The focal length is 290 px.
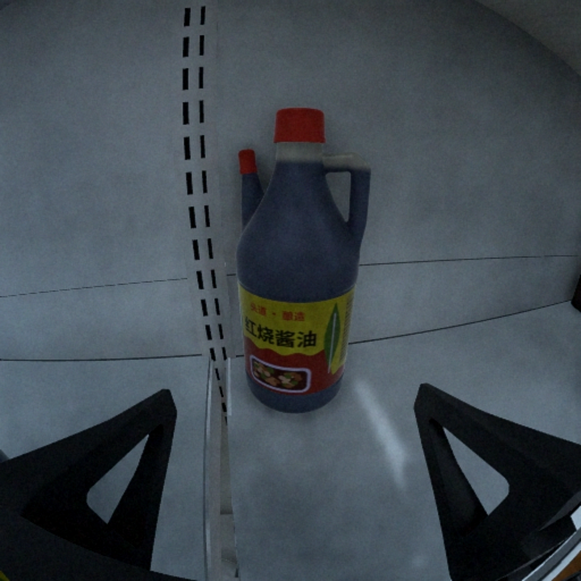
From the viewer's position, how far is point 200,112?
181mm

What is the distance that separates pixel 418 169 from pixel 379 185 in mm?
43

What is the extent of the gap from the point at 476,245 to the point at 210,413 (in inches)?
12.81

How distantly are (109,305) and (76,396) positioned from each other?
3.82 inches

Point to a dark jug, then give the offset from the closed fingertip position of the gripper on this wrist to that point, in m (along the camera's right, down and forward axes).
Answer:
(279, 306), offset (-0.009, -0.034, 0.069)

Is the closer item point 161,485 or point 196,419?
point 161,485

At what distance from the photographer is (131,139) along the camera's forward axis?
0.594 ft

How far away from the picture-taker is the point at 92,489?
0.462 ft

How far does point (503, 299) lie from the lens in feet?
1.116

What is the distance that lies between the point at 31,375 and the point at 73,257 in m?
0.161

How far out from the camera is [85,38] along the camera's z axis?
0.423 feet

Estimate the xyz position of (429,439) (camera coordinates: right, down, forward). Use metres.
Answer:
(0.052, 0.056, 0.091)

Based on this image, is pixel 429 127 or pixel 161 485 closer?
pixel 161 485

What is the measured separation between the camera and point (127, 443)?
2.75 inches

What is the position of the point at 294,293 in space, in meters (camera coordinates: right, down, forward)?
(0.002, 0.002, 0.170)

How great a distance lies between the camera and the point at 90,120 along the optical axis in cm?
16.5

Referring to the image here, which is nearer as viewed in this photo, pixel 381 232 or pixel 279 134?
pixel 279 134

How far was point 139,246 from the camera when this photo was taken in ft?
0.729
